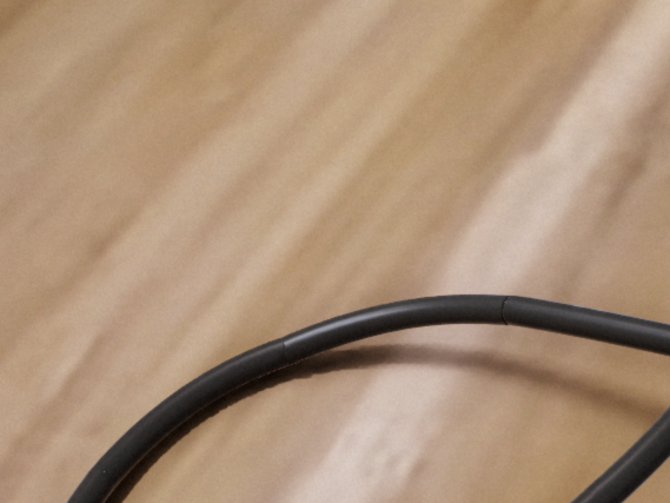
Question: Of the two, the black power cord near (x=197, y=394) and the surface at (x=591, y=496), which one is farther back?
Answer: the black power cord near (x=197, y=394)

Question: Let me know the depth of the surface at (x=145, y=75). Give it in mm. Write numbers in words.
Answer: four hundred sixty-four millimetres

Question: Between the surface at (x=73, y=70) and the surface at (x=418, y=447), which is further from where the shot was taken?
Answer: the surface at (x=73, y=70)

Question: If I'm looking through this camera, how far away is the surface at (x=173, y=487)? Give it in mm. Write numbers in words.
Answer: four hundred three millimetres

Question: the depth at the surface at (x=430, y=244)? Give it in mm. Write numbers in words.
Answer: four hundred thirty-three millimetres

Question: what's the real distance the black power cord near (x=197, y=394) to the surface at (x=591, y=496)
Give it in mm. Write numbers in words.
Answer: seventy-four millimetres

